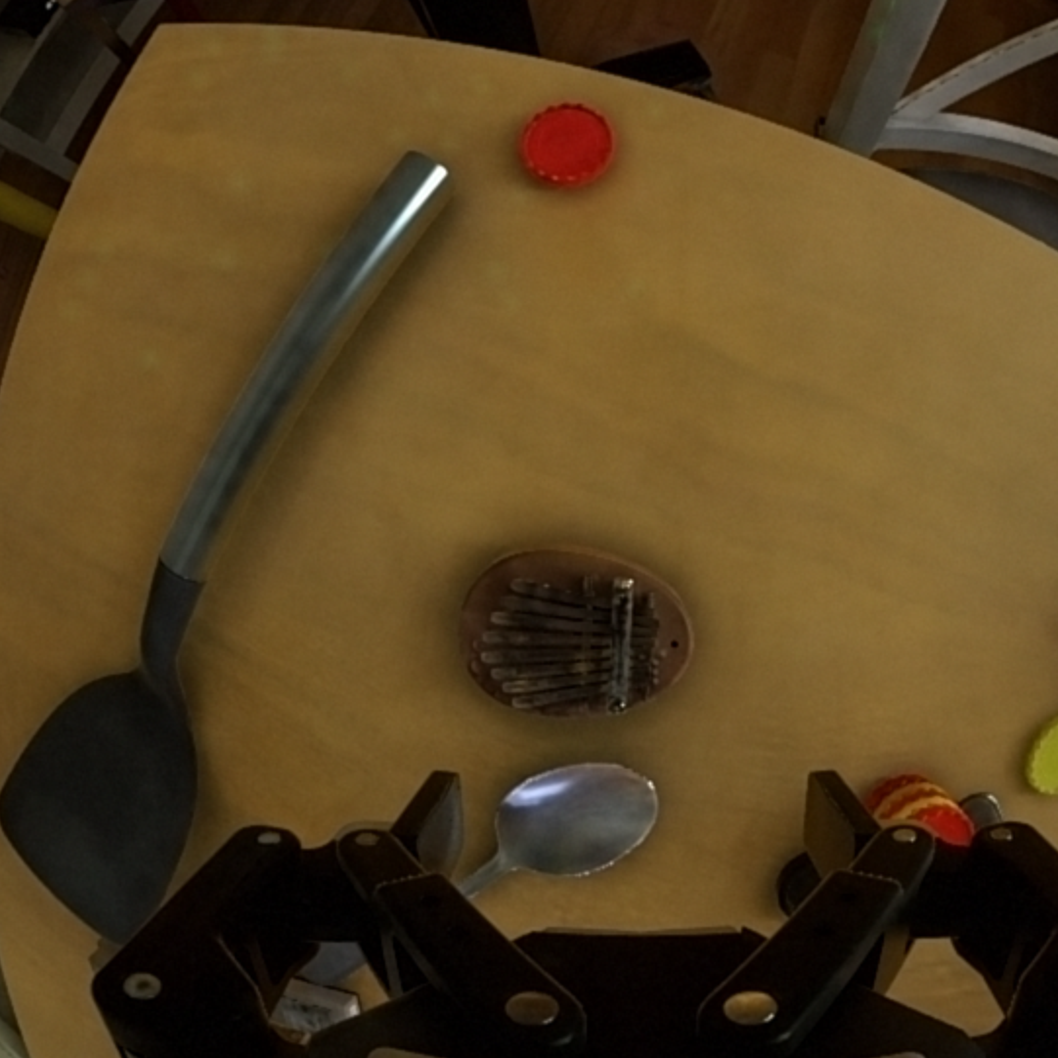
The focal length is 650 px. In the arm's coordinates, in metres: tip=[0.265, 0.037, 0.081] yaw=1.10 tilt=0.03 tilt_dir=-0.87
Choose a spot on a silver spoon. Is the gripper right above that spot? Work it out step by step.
Silver spoon: at (575, 798)
Where the gripper would land: (633, 731)
Offset right in the picture ≈ -0.019 m
Offset up in the picture ≈ -0.022 m
Picture right, in the arm's axes = (cos(yaw), sin(yaw)) = (cos(1.10), sin(1.10)) = (0.454, 0.891)
Picture up, in the arm's axes = (-sin(yaw), cos(yaw)) = (-0.891, 0.454)
Move = offset right · picture right + offset up · picture up = -0.019 · (0.454, 0.891) + (-0.022) · (-0.891, 0.454) = (0.011, -0.027) m
Goal = tip + move = (0.265, 0.037) + (0.011, -0.027) = (0.276, 0.010) m
Distance to move = √(0.011² + (-0.027)²) = 0.029 m
Lined up (within 0.02 m)? 0.029 ≥ 0.02, so no
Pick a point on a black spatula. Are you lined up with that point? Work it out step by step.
Black spatula: at (137, 804)
Where the gripper would land: (633, 731)
Offset right in the picture ≈ -0.196 m
Offset up in the picture ≈ -0.048 m
Picture right, in the arm's axes = (cos(yaw), sin(yaw)) = (cos(1.10), sin(1.10)) = (0.454, 0.891)
Picture up, in the arm's axes = (-sin(yaw), cos(yaw)) = (-0.891, 0.454)
Move = offset right · picture right + offset up · picture up = -0.196 · (0.454, 0.891) + (-0.048) · (-0.891, 0.454) = (-0.046, -0.196) m
Goal = tip + move = (0.265, 0.037) + (-0.046, -0.196) = (0.219, -0.159) m
Distance to move = √((-0.046)² + (-0.196)²) = 0.201 m
Lined up (within 0.02 m)? 0.201 ≥ 0.02, so no
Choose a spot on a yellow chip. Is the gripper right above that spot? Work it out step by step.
Yellow chip: at (1057, 749)
Where the gripper would land: (633, 731)
Offset right in the picture ≈ 0.162 m
Offset up in the picture ≈ -0.023 m
Picture right, in the arm's axes = (cos(yaw), sin(yaw)) = (cos(1.10), sin(1.10)) = (0.454, 0.891)
Picture up, in the arm's axes = (-sin(yaw), cos(yaw)) = (-0.891, 0.454)
Move = offset right · picture right + offset up · picture up = 0.162 · (0.454, 0.891) + (-0.023) · (-0.891, 0.454) = (0.094, 0.134) m
Goal = tip + move = (0.265, 0.037) + (0.094, 0.134) = (0.359, 0.171) m
Distance to move = √(0.094² + 0.134²) = 0.164 m
Lined up (within 0.02 m)? 0.164 ≥ 0.02, so no
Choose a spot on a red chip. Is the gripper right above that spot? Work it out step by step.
Red chip: at (587, 137)
Where the gripper would land: (633, 731)
Offset right in the picture ≈ -0.015 m
Offset up in the picture ≈ 0.200 m
Picture right, in the arm's axes = (cos(yaw), sin(yaw)) = (cos(1.10), sin(1.10)) = (0.454, 0.891)
Picture up, in the arm's axes = (-sin(yaw), cos(yaw)) = (-0.891, 0.454)
Move = offset right · picture right + offset up · picture up = -0.015 · (0.454, 0.891) + 0.200 · (-0.891, 0.454) = (-0.185, 0.077) m
Goal = tip + move = (0.265, 0.037) + (-0.185, 0.077) = (0.080, 0.114) m
Distance to move = √((-0.185)² + 0.077²) = 0.200 m
Lined up (within 0.02 m)? 0.200 ≥ 0.02, so no
